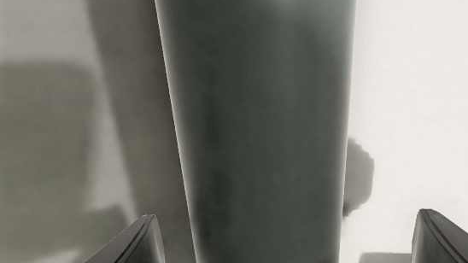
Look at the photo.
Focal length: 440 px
Operator: How far away is the point at x=135, y=8 from the hand's fingertips? No need to be exact.
Robot: 6 cm
Operator: Please say whether the point at x=85, y=254 lies to the right of the robot's hand. Reply YES or NO.
Robot: NO
Operator: Along the gripper's pointing direction, would the point at x=85, y=254 lie beyond a 1 cm advance? Reply YES or NO.
Robot: YES
